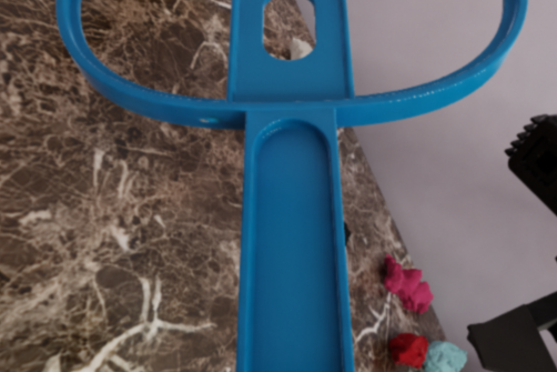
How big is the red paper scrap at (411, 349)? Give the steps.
True size ≈ 3.5 cm
Edges: (388, 345), (425, 353)
Size in pixels = √((425 - 388)² + (353 - 345)²) = 38 px
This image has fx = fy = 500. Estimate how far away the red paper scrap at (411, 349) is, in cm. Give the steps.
Depth = focal length × true size / size in pixels = 500 × 3.5 / 38 = 46.1 cm
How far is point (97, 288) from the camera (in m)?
0.24
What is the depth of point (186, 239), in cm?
30.7
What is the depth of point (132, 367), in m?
0.24
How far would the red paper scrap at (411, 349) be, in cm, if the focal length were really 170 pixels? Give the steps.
Depth = focal length × true size / size in pixels = 170 × 3.5 / 38 = 15.7 cm
